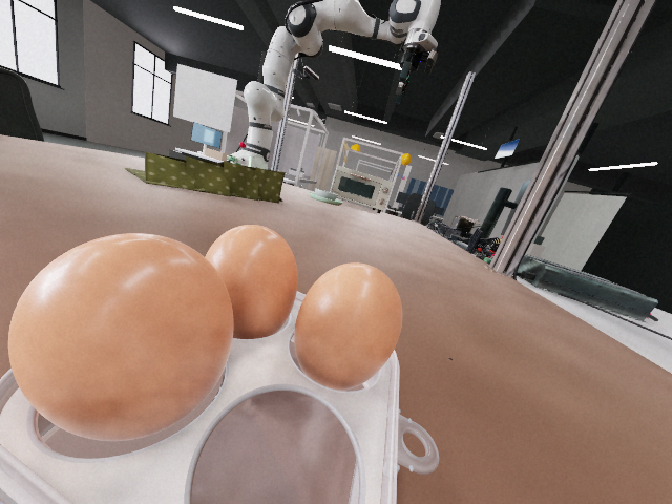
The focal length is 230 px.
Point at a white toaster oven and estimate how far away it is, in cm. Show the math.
Pixel: (364, 191)
Edges: (332, 180), (387, 198)
Span in pixels = sqrt((387 - 332)**2 + (198 - 180)**2) = 58 px
Actual span ~ 35.6 cm
Depth = focal length * actual span / span in pixels = 230 * 35.6 / 58 = 141.2 cm
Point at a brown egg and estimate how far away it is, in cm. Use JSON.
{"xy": [144, 370], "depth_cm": 4.6}
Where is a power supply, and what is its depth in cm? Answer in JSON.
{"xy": [643, 305], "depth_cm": 52.8}
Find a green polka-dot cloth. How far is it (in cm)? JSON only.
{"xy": [168, 173], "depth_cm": 47.6}
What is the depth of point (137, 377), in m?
0.04
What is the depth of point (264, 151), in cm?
109.7
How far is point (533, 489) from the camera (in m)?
0.10
